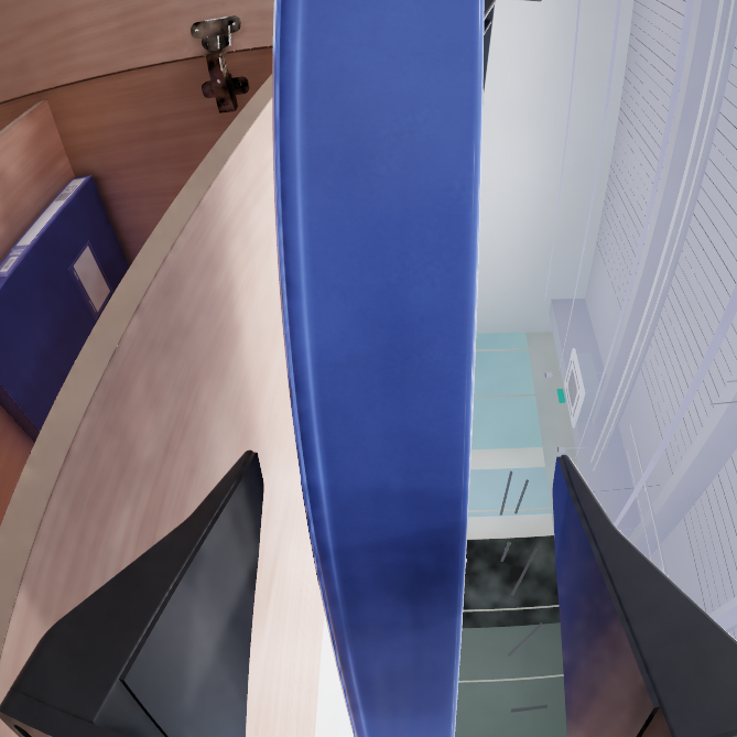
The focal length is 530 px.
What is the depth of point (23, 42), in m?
0.50
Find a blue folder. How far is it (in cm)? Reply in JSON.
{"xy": [416, 17], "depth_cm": 8.1}
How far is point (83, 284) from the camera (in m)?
0.61
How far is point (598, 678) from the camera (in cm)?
8.0
